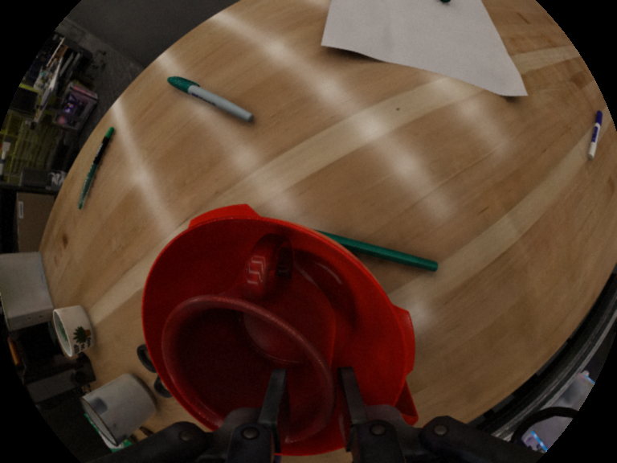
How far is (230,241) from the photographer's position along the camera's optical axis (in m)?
0.127

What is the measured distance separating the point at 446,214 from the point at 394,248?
0.162 ft

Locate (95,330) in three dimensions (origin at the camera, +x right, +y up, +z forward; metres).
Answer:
(-0.345, -0.161, 0.217)

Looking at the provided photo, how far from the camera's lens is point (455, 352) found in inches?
5.61

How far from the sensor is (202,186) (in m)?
0.176

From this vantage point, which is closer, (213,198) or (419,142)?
(419,142)

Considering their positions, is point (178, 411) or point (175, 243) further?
point (178, 411)

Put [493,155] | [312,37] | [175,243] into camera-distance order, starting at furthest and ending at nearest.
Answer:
1. [312,37]
2. [493,155]
3. [175,243]

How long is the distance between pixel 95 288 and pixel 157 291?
254mm

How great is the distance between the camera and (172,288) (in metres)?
0.115

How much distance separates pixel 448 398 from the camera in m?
0.141

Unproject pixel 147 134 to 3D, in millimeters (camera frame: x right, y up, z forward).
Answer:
(-182, 109, 190)

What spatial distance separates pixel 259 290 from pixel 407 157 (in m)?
0.137

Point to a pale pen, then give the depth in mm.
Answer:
[242,114], 161 mm

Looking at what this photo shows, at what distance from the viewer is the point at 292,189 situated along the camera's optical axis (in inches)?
6.44

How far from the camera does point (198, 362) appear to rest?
4.20 inches

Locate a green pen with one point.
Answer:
(387, 255)

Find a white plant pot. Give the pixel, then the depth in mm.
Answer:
(79, 332), 188 mm

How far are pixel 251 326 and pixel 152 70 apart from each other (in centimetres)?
34.1

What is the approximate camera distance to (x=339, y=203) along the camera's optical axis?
0.519 ft
